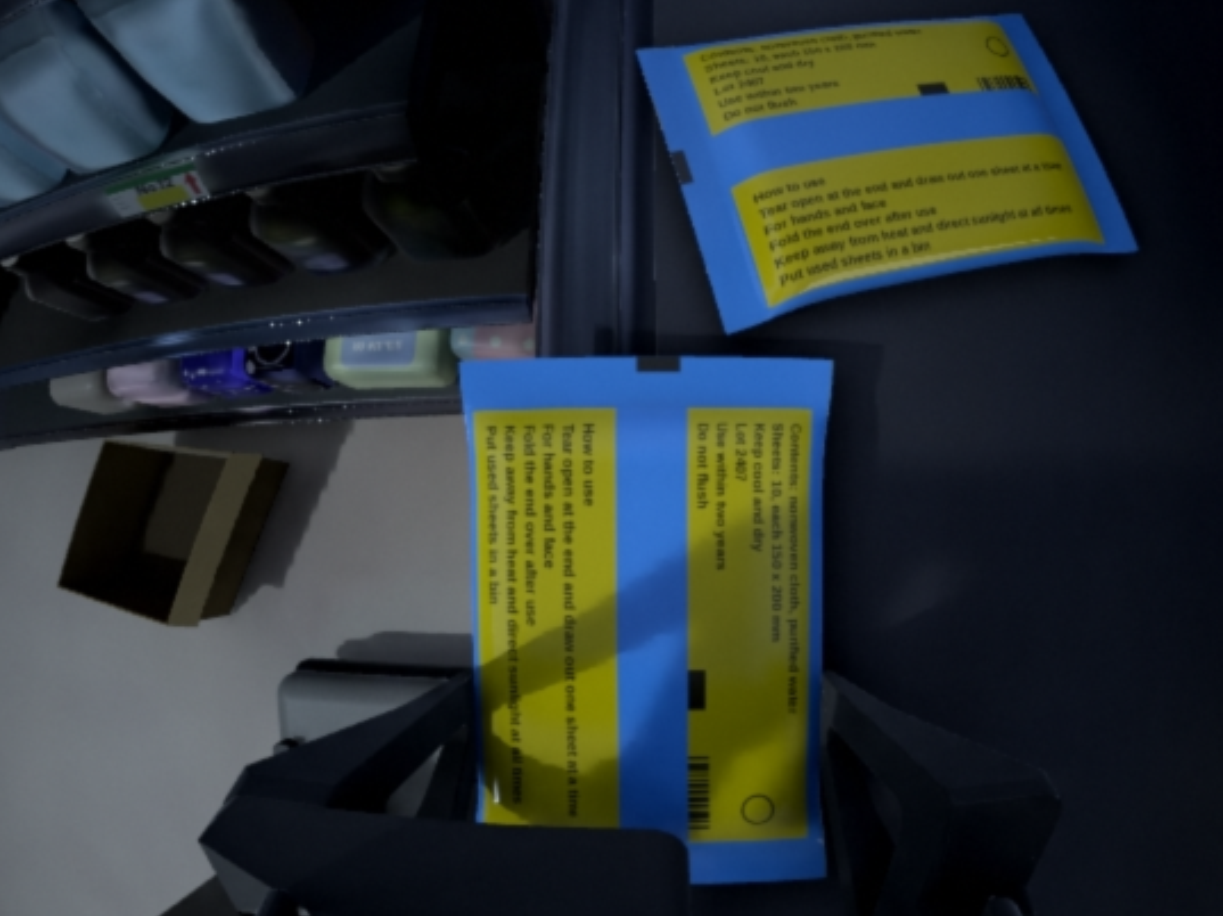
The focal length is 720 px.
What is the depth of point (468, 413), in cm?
16.6
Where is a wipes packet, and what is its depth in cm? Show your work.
Pixel: (600, 491)
Edge pixels: (474, 620), (821, 620)
Apparent size = 821 − 474 = 347 px
Actual size ≈ 8.0 cm
Depth = focal length × actual size / apparent size = 720 × 8.0 / 347 = 16.6 cm
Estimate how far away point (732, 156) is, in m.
0.169
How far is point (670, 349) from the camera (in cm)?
18.0
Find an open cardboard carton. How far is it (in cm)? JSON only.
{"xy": [137, 550], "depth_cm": 118.7}
